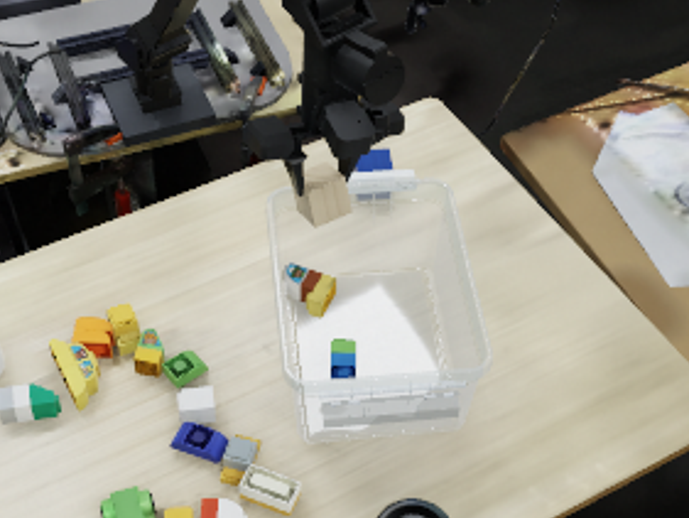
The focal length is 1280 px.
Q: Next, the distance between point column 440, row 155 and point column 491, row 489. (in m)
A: 0.57 m
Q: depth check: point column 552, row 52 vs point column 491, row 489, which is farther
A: point column 552, row 52
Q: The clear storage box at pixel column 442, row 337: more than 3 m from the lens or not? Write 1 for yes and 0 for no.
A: 0
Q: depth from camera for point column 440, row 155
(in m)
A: 1.89 m
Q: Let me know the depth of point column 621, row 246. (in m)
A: 1.92 m
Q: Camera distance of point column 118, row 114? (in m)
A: 1.90 m
